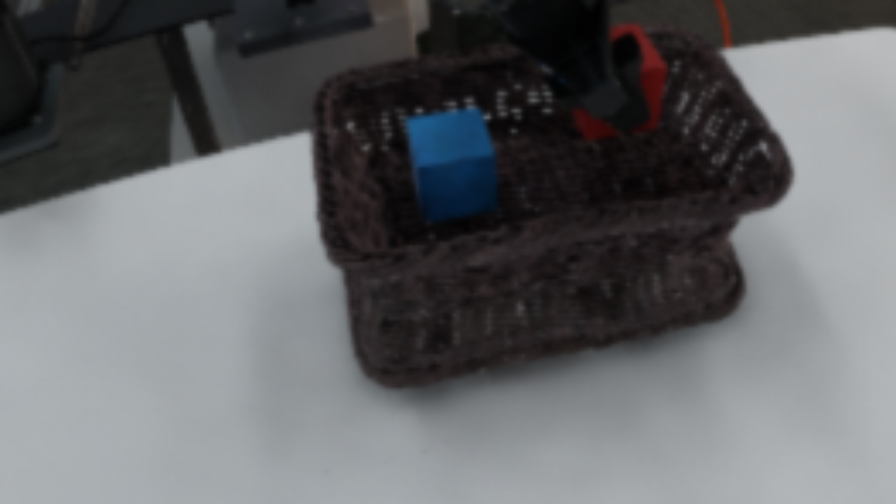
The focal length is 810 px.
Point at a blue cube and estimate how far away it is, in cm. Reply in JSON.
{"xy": [461, 161], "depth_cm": 48.6}
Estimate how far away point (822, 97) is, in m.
0.770
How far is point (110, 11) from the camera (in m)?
0.818
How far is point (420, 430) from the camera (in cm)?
52.4
